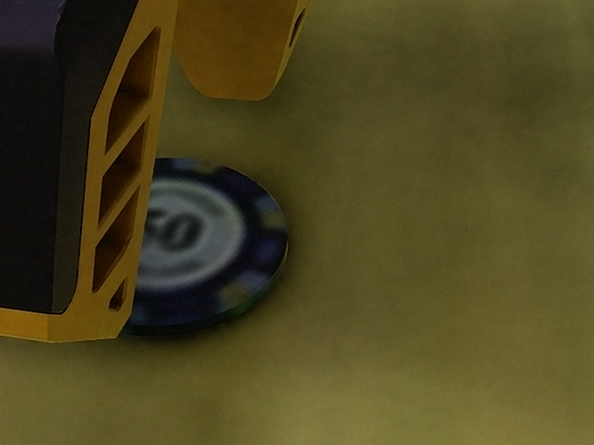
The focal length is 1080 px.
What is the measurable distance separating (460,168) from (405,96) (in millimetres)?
24

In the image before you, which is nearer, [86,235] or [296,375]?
[86,235]

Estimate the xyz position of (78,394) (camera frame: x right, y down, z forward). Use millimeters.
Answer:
(-31, 24, 154)

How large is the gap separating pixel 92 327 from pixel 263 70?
0.074 meters

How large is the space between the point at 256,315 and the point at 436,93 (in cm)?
6.9

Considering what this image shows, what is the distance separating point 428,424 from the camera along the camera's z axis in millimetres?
150

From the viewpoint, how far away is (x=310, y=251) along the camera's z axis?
17.7cm

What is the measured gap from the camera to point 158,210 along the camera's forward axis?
17.8 cm

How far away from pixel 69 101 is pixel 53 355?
77mm

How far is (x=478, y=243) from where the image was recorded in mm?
179

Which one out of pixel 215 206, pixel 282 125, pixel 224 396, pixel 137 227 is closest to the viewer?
pixel 137 227

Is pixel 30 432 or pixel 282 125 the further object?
pixel 282 125

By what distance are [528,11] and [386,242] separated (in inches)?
3.26

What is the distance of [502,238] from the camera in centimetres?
18.0

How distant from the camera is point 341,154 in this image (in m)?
0.196

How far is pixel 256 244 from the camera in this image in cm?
17.2

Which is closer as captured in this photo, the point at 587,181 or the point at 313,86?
the point at 587,181

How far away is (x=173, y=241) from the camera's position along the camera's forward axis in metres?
0.172

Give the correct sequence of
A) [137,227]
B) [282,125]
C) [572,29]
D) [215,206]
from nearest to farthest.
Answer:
[137,227], [215,206], [282,125], [572,29]

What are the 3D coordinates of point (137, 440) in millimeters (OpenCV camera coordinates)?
(-22, 30, 148)

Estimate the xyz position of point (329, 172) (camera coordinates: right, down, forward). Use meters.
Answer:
(0.006, -0.009, 0.192)

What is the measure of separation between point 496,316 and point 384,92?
62mm

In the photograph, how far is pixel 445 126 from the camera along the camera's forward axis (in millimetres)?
203
